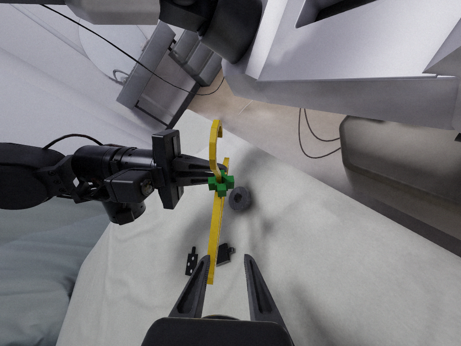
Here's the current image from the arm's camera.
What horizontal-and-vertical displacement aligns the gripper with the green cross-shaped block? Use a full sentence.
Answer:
In the wrist camera view, aligning the jaws with the green cross-shaped block takes a move of 0.004 metres right and 0.066 metres up.
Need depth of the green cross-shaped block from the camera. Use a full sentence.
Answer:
The estimated depth of the green cross-shaped block from the camera is 0.161 metres.
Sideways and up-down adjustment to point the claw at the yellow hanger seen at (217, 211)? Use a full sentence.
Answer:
To line the gripper up with the yellow hanger seen at (217, 211), it should move 0.011 metres left and 0.031 metres up.
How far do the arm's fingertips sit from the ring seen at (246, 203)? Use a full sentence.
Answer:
Right now, the ring is 0.149 metres from the gripper tips.
